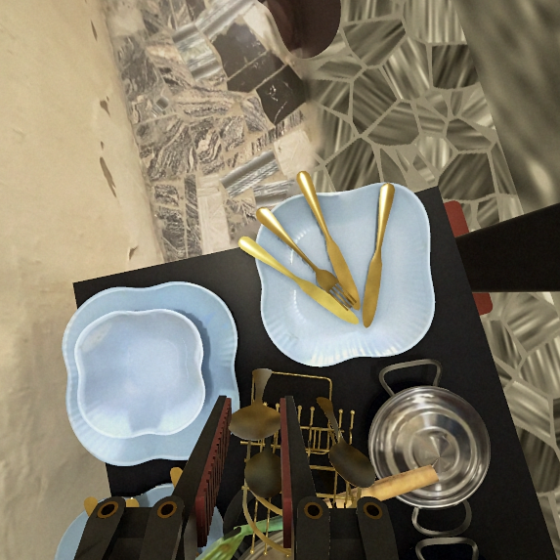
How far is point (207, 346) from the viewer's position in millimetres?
434

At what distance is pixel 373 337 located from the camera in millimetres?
430

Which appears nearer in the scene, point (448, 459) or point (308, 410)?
point (448, 459)

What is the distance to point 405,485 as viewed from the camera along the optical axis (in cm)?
31.1

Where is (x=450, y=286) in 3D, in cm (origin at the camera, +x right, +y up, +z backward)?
(25.7, -1.1, -44.5)

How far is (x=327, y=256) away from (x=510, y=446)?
0.387 metres

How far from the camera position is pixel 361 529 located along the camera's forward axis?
0.295ft

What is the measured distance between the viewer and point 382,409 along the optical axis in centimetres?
37.6

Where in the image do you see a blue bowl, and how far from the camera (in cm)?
[140, 372], 42.9 cm

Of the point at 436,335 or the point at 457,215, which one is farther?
the point at 457,215

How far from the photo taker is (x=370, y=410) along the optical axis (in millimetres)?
418

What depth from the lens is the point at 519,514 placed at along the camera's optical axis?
42.8 centimetres

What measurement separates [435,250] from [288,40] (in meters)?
1.169

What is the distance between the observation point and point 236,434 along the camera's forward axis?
0.157m

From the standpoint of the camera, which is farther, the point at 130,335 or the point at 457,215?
the point at 457,215

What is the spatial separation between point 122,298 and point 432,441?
1.497ft

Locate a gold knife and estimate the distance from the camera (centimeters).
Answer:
[314,202], 42.3 centimeters

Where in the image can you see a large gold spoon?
[350,461]

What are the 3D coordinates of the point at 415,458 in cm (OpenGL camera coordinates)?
(16.9, -22.3, -36.4)

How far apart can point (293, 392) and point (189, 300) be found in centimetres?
20.8
